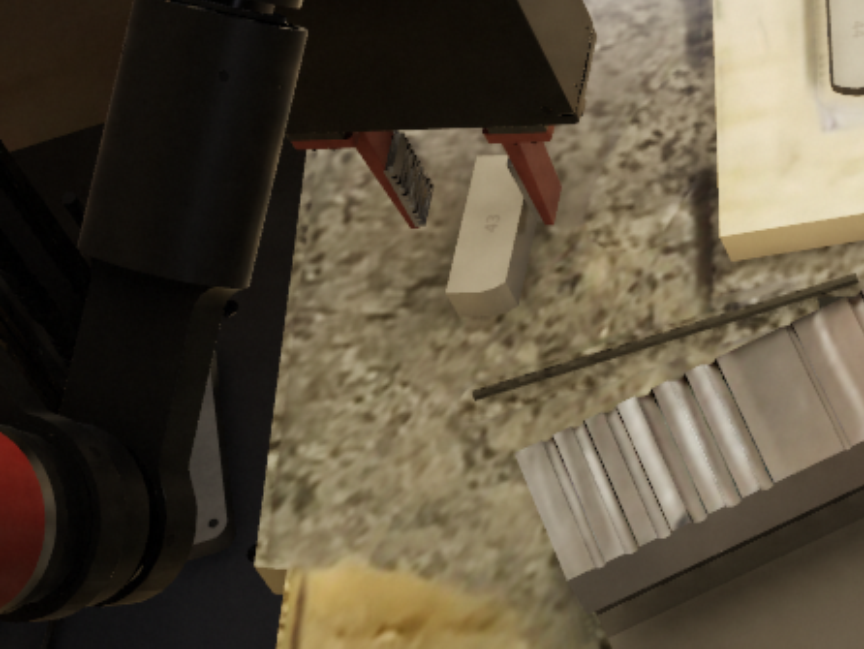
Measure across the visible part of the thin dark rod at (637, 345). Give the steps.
Real size: about 16.0 cm
Edge pixels: (473, 396), (857, 277)
Apparent size = sqrt((857 - 473)^2 + (396 - 277)^2) = 402 px
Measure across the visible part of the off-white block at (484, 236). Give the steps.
Real size: about 2.9 cm
Edge pixels: (459, 231), (530, 246)
Apparent size = sqrt((530 - 459)^2 + (246 - 231)^2) = 73 px
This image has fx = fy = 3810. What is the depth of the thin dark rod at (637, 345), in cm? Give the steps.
Distance from the camera = focal length * real size / apparent size = 3810 * 16.0 / 402 = 151.6 cm
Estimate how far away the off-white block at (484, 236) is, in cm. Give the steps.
Distance from the camera = focal length * real size / apparent size = 3810 * 2.9 / 73 = 151.4 cm
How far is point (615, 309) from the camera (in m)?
1.524
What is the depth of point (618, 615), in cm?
141.3
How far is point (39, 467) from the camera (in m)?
1.229
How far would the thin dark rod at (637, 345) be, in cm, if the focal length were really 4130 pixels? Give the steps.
Distance from the camera = focal length * real size / apparent size = 4130 * 16.0 / 402 = 164.4 cm
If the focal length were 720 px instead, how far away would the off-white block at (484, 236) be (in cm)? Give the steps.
Distance from the camera = focal length * real size / apparent size = 720 * 2.9 / 73 = 28.6 cm
